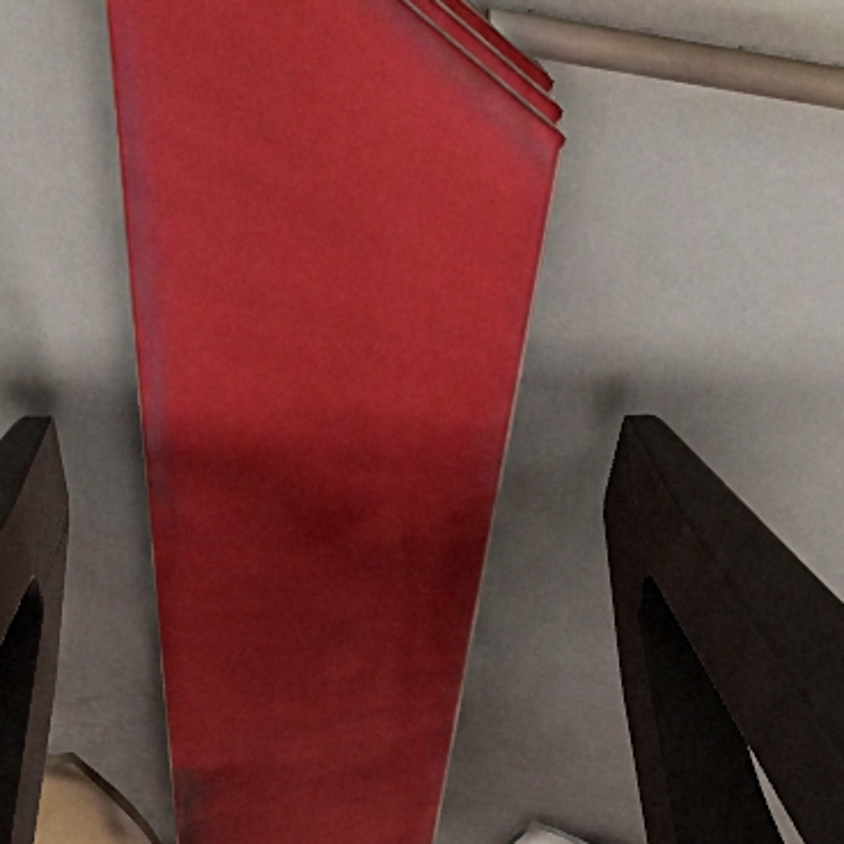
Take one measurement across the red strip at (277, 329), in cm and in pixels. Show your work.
Physical size: about 3.3 cm
Endpoints: (133, 342), (534, 307)
Size in pixels = sqrt((534 - 133)^2 + (342 - 307)^2) = 403 px
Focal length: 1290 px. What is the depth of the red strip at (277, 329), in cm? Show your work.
Depth = focal length * physical size / size in pixels = 1290 * 3.3 / 403 = 10.6 cm
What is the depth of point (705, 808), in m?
0.108
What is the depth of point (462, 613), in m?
0.133
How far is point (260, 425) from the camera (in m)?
0.115
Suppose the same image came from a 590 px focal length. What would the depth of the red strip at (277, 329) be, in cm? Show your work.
Depth = focal length * physical size / size in pixels = 590 * 3.3 / 403 = 4.8 cm
